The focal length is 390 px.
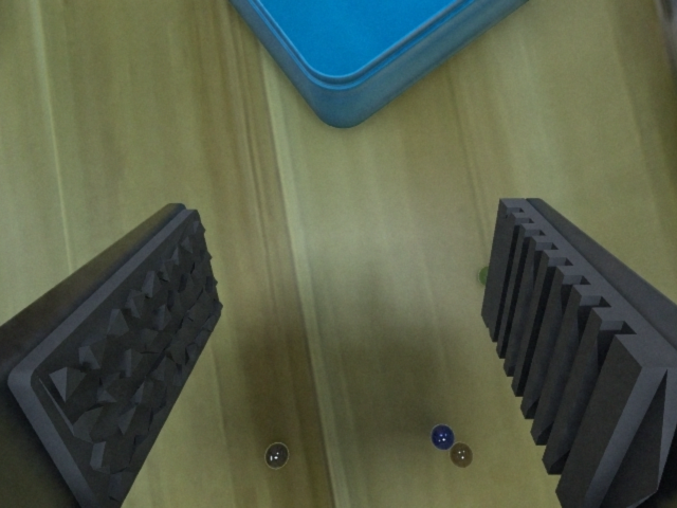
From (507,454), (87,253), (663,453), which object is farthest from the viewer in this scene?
(87,253)

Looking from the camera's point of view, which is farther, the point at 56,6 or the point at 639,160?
the point at 56,6

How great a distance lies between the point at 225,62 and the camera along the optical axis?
27.3 centimetres

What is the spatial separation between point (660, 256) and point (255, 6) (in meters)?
0.290

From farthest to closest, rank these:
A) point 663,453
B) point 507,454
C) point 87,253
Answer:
point 87,253, point 507,454, point 663,453

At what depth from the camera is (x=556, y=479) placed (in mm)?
235

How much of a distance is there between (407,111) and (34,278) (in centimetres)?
27.2

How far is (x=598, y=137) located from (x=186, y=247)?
283 millimetres

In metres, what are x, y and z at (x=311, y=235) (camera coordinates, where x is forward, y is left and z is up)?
(0.259, 0.017, 0.012)

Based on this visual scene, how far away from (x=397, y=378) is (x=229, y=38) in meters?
0.256

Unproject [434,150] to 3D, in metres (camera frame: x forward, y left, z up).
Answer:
(0.258, -0.064, 0.069)

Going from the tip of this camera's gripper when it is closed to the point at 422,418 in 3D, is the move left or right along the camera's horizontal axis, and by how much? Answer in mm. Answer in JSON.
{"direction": "right", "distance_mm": 50}

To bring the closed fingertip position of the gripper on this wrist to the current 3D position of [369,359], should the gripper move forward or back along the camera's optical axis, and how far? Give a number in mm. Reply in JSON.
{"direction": "forward", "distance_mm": 179}

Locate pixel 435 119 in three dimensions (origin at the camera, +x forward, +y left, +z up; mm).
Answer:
(260, -65, 91)

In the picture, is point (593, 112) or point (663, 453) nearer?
point (663, 453)

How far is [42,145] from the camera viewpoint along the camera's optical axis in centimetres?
27.7

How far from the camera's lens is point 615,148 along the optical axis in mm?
250

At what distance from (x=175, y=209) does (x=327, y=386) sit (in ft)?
0.680

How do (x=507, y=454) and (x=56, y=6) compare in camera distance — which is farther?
(x=56, y=6)

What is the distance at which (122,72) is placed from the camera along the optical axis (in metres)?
0.277

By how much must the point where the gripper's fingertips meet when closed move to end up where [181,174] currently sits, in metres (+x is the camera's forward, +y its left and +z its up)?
(0.197, 0.108, 0.055)

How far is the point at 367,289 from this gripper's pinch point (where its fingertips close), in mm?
184

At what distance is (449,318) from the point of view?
0.248 metres

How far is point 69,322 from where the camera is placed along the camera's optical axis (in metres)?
0.041

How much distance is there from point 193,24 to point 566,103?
0.261 metres

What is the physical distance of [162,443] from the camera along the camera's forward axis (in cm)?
25.4

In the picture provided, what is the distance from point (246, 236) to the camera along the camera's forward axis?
26.2 cm
